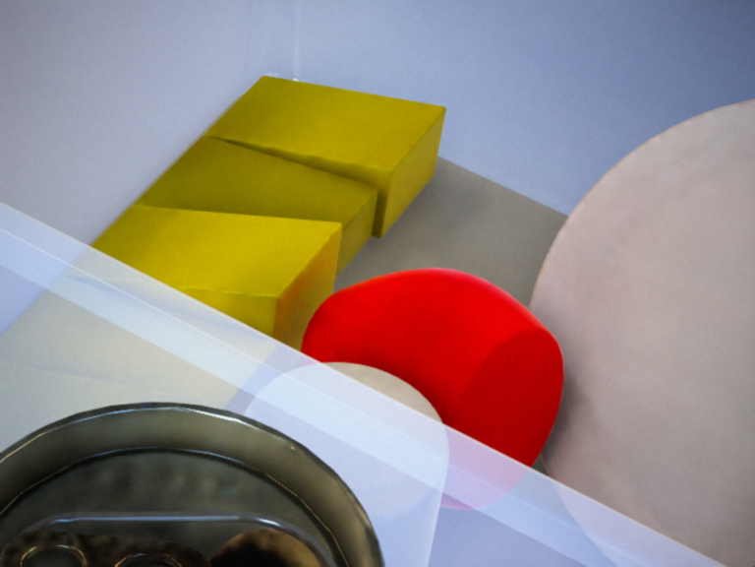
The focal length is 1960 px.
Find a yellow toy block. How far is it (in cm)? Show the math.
Location: (306, 120)
Edge pixels: (257, 80), (427, 182)
Size in the image = √((427 − 257)² + (182 − 80)²) = 198 px
Physical size ≈ 4.9 cm
Depth = focal length × physical size / size in the image = 1960 × 4.9 / 198 = 48.5 cm
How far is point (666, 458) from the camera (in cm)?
39.3
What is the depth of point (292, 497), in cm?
25.0
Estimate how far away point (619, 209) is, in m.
0.411
